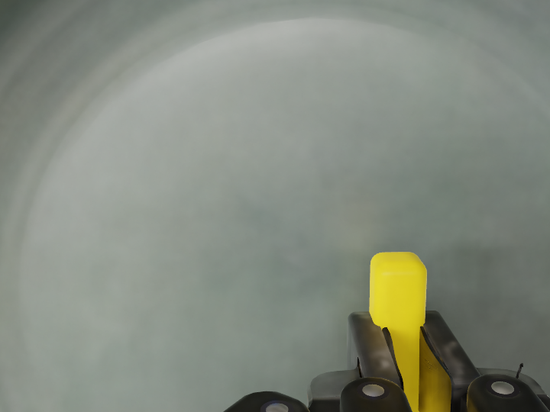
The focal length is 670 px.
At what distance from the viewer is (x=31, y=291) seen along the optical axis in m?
0.20

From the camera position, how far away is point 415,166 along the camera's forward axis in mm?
191

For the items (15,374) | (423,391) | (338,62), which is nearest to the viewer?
(423,391)

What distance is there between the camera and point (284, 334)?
0.666 ft

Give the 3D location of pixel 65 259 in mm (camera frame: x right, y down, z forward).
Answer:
(-63, 16, 199)

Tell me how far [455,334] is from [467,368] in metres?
0.07

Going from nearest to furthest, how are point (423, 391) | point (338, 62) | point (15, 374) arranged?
point (423, 391) → point (338, 62) → point (15, 374)

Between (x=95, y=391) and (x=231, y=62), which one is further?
(x=95, y=391)

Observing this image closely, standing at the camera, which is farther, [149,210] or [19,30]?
[149,210]

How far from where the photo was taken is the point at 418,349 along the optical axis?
0.515ft

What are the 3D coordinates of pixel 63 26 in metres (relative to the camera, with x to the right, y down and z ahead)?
(-0.056, -0.048, 0.176)

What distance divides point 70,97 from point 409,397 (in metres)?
0.12

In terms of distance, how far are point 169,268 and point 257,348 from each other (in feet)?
0.12

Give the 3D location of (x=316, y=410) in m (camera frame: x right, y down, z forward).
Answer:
(0.008, 0.039, 0.127)

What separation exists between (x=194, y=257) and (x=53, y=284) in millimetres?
44

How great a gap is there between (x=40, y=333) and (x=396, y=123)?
0.12 meters

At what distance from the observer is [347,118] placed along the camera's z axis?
0.618 ft

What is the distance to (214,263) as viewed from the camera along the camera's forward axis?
0.649 feet

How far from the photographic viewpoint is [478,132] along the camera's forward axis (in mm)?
190

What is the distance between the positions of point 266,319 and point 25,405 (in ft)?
0.27

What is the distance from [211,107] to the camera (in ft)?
0.62

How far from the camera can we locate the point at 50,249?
0.650 feet

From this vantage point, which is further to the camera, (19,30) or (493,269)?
(493,269)
